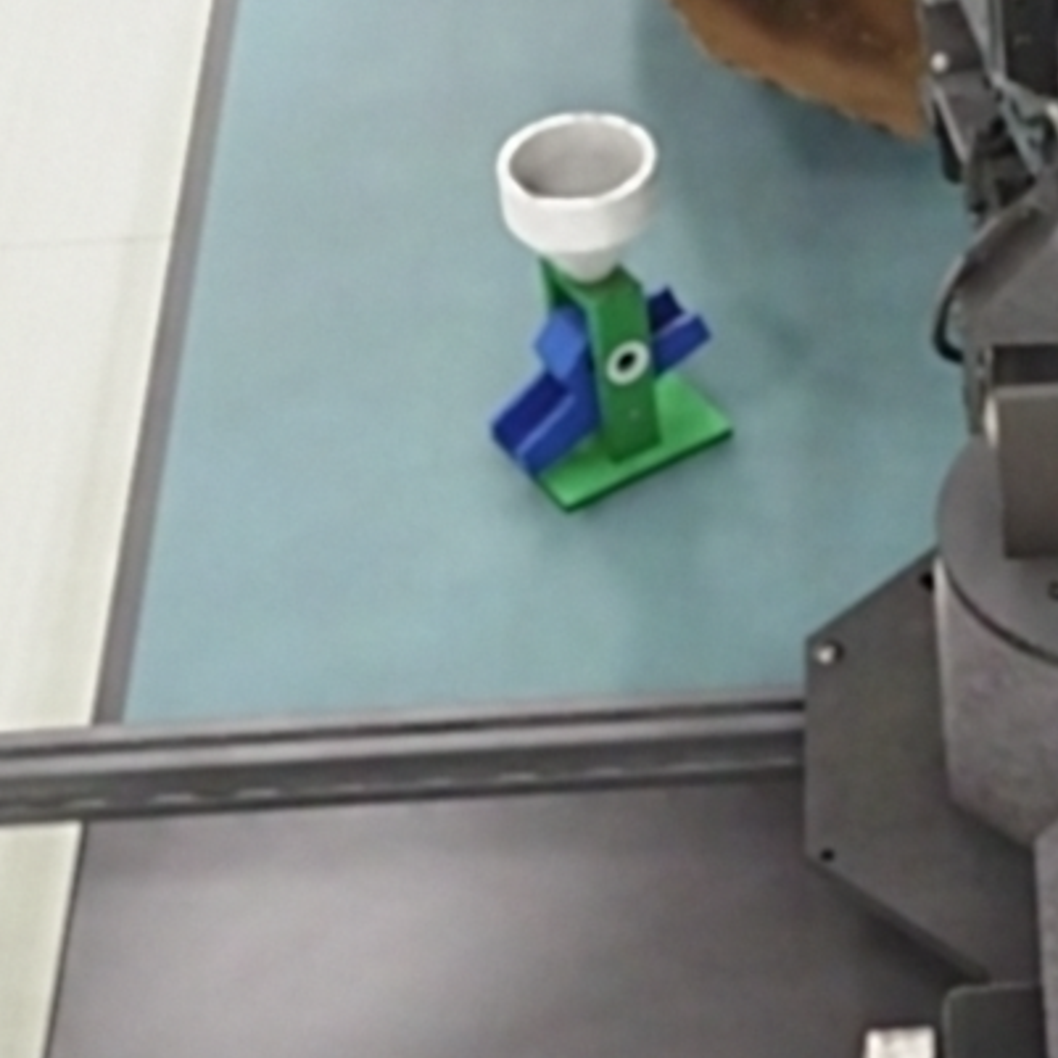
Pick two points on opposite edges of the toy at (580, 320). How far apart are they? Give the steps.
Actual span ≈ 11.4 cm
Edge pixels: (523, 132), (631, 485)
Span in the image = √((631 - 523)² + (485 - 132)²) = 369 px
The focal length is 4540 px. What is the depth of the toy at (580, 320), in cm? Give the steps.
Depth = focal length × actual span / span in the image = 4540 × 11.4 / 369 = 140.3 cm
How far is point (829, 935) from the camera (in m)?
1.234
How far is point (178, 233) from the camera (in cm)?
149.2
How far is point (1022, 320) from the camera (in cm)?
113.1
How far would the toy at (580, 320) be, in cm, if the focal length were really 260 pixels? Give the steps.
Depth = focal length × actual span / span in the image = 260 × 11.4 / 369 = 8.0 cm
